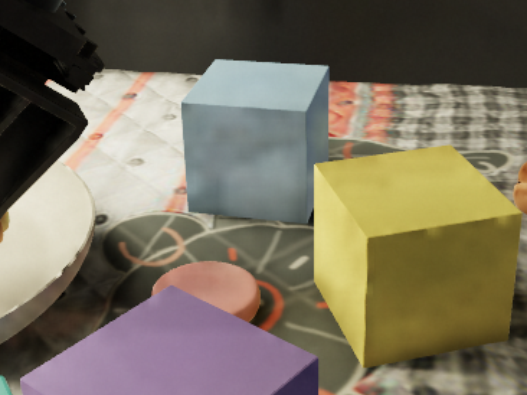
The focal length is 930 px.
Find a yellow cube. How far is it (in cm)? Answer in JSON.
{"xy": [449, 253], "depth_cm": 33.6}
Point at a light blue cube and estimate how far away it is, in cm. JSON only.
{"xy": [261, 116], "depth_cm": 42.8}
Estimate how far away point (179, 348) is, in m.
0.27
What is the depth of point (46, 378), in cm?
25.7
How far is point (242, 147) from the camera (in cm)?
43.8
